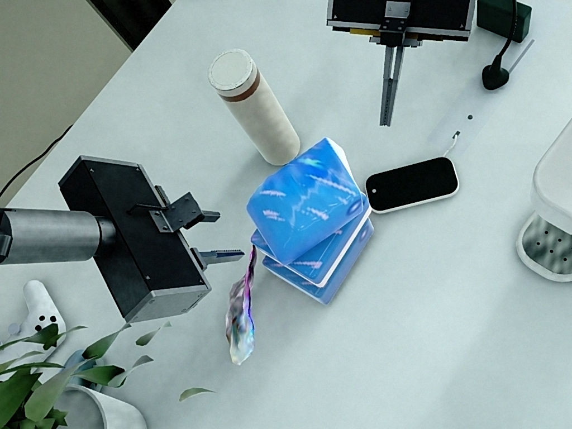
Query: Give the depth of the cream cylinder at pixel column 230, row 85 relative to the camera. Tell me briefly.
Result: The depth is 27.6 inches.
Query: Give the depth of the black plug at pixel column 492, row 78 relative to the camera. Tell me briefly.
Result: The depth is 32.4 inches.
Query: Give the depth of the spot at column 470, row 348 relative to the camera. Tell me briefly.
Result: The depth is 28.4 inches.
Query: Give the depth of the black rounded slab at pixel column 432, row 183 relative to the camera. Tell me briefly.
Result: The depth is 31.4 inches.
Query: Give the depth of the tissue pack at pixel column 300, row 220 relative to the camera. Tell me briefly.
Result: The depth is 26.2 inches.
